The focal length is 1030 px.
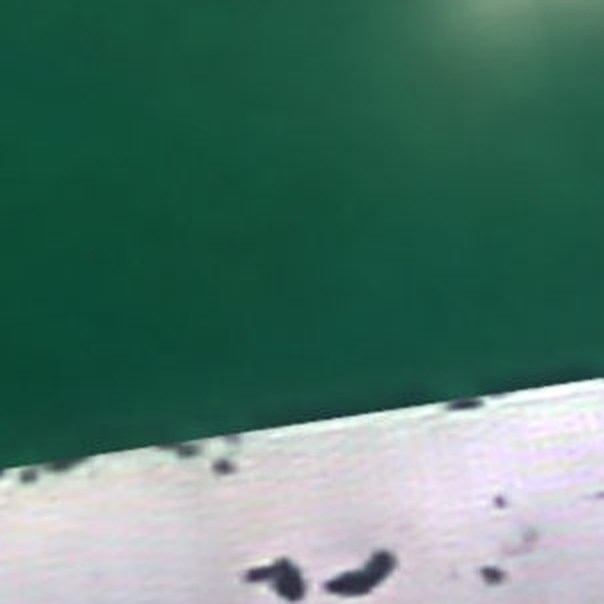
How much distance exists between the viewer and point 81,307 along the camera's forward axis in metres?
0.184

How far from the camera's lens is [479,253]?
196 mm

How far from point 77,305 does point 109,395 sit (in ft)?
0.060

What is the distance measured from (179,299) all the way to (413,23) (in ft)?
0.259

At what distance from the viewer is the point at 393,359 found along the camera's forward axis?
0.186 metres

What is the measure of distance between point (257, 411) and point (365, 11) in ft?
0.296

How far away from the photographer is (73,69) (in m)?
0.204

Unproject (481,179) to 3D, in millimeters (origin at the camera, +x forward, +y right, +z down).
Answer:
(203, 35, -24)

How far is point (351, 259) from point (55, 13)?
0.262ft

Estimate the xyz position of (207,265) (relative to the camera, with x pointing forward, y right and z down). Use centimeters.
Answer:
(19.0, -1.8, -0.7)

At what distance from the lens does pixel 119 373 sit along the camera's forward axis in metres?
0.179

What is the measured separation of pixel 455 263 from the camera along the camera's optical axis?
19.5cm

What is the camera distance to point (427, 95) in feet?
0.688

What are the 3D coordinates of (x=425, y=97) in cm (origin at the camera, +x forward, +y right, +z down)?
(20.9, 2.4, -4.1)

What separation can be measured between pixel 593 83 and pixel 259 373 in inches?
3.69

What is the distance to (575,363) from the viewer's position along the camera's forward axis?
0.621 feet

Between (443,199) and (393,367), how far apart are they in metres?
0.036

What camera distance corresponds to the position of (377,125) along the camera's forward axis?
206 mm
